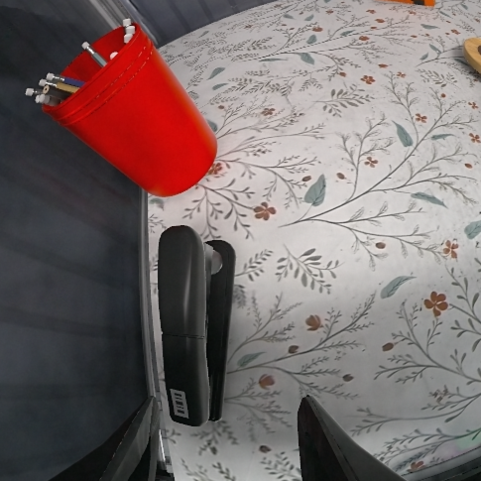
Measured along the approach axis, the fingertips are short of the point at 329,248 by 133 millimeters.
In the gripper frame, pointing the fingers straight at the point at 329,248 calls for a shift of 81 millimeters to the right and 16 millimeters up.
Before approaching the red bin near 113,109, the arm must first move 84 millimeters to the left and 124 millimeters up.
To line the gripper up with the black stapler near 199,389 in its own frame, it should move 19 millimeters to the left and 64 millimeters down.
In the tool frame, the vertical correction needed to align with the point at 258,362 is 64 millimeters down.
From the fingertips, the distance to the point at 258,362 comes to 115 millimeters.
